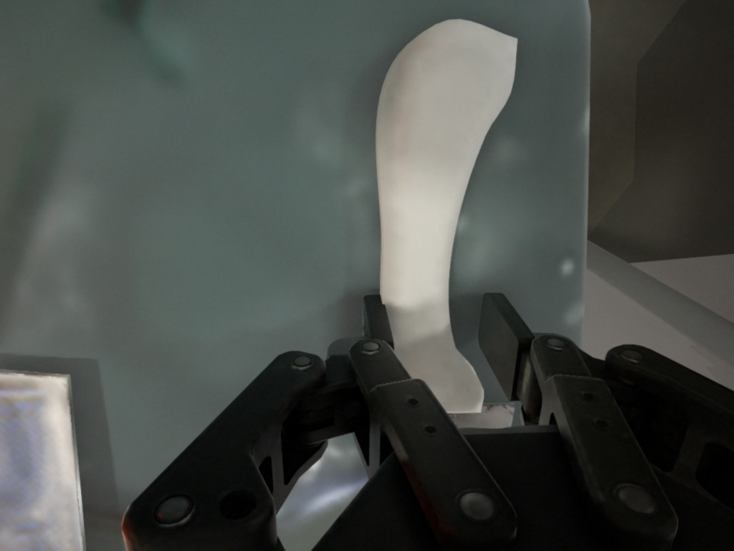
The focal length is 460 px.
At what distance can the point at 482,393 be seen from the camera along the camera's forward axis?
0.17 metres

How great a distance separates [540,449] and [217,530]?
0.06m

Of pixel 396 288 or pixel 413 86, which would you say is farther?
pixel 396 288

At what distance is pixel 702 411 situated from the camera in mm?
103

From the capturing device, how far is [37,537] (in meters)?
0.19

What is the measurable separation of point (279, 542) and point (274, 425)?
0.079ft

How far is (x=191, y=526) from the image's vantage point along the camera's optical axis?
0.07 meters

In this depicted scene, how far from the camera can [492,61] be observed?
0.414 feet

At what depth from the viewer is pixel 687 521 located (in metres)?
0.08

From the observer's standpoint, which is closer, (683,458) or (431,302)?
(683,458)

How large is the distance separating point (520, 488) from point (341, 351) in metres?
0.06

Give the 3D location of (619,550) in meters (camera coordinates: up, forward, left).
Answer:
(-0.041, 0.069, -0.038)

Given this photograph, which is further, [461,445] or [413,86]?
[413,86]

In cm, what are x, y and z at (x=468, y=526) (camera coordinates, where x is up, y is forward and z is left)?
(-3.6, 6.7, -1.5)

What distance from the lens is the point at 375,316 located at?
0.483ft

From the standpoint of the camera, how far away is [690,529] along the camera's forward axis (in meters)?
0.07

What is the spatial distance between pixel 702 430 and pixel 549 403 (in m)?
0.03
